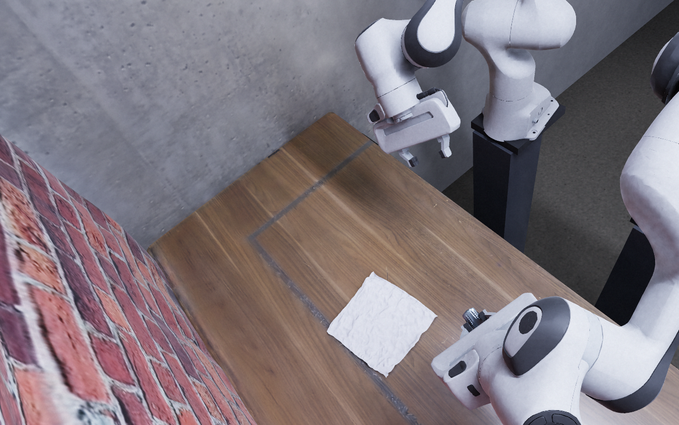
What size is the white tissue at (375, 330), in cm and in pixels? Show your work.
Actual span: about 19.6 cm
Endpoints: (356, 355), (405, 292)
Apparent span = sqrt((405 - 356)^2 + (355 - 292)^2) = 80 px
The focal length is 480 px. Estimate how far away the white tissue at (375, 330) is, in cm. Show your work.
Depth = focal length * actual span / apparent span = 480 * 19.6 / 80 = 117.6 cm
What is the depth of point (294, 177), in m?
1.492
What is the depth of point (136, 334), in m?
0.817
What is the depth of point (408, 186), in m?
1.368
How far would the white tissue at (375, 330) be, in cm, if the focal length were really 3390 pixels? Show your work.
Depth = focal length * actual span / apparent span = 3390 * 19.6 / 80 = 830.5 cm
